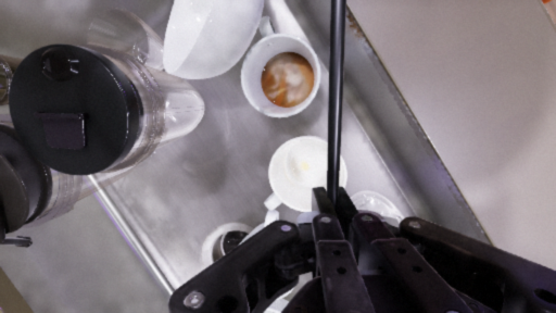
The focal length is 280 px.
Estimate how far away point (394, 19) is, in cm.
17.8
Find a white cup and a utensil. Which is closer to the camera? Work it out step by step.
White cup: at (285, 74), depth: about 35.7 cm
Utensil: at (335, 64), depth: about 13.3 cm
Comparison: 13.3 < 35.7
Closer to the camera: utensil
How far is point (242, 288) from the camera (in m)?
0.085
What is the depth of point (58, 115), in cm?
19.3
